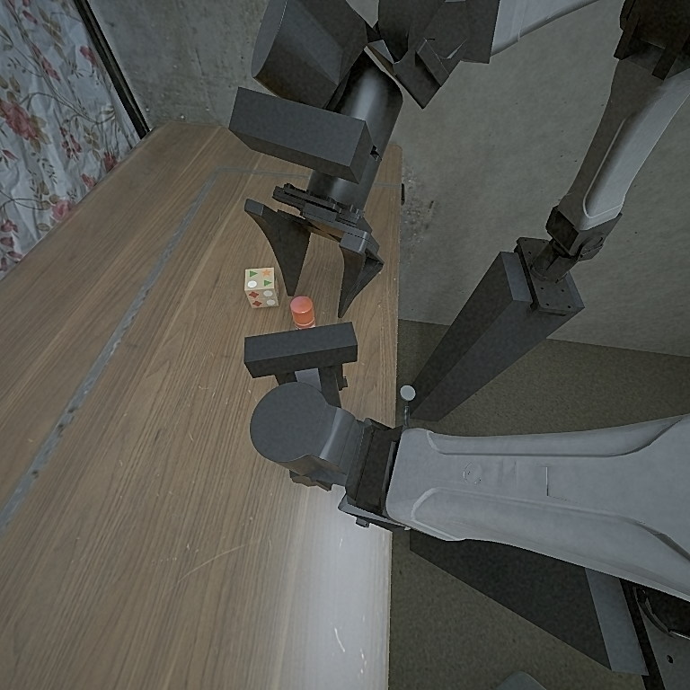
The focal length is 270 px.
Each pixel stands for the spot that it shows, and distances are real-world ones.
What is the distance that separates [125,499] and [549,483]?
0.448 meters

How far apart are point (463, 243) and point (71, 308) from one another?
1.184 meters

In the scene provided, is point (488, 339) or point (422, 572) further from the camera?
point (422, 572)

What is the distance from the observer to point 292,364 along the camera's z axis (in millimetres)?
225

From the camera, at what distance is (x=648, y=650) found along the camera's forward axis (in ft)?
0.937

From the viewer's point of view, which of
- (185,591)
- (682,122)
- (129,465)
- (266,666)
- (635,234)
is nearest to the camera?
(266,666)

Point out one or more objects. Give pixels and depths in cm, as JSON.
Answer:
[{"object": "orange glue stick cap", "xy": [305, 310], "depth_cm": 32.8}, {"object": "cube", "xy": [265, 296], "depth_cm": 47.5}]

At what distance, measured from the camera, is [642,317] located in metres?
1.308

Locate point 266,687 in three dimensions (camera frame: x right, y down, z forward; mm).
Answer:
(-77, 337, 269)

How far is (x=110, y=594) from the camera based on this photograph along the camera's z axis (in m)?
0.298

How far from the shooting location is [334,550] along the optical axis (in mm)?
326

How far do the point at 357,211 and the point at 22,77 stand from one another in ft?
2.582

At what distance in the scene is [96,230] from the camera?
1.921 feet

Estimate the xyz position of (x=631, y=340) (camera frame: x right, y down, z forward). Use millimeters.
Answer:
(1526, -26, 1459)

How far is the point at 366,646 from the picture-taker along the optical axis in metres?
0.286

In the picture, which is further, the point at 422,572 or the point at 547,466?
the point at 422,572

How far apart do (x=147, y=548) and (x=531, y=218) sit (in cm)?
130.0

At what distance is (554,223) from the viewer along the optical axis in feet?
1.531
